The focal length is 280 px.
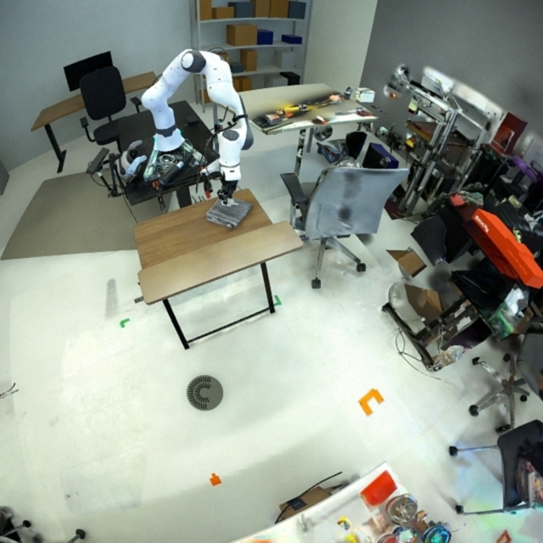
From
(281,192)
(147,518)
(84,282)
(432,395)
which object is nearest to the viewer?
(147,518)

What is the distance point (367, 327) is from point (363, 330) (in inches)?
1.52

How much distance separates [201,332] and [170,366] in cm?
29.7

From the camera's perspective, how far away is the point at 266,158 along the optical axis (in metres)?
2.814

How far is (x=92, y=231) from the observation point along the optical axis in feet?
6.984

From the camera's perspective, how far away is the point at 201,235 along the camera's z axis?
1233 mm

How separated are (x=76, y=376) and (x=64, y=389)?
13.3 cm

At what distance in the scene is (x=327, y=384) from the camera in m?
1.564

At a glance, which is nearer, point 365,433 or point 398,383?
point 365,433

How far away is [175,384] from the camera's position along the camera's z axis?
1.504 meters

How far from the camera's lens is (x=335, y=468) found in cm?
127.4

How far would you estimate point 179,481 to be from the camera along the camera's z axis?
1.181 m

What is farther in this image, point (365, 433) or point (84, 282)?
point (84, 282)

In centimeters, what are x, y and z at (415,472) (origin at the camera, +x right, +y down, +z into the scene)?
(87.3, 121.9, 123.6)

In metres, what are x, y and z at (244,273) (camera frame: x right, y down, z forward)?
(-0.189, 0.015, 1.977)

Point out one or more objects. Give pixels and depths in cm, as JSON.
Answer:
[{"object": "office chair", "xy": [351, 195], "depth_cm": 134.6}, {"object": "grey towel", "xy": [225, 217], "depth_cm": 127.1}]

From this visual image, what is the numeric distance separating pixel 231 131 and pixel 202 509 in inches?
73.41

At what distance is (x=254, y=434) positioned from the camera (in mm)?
1377
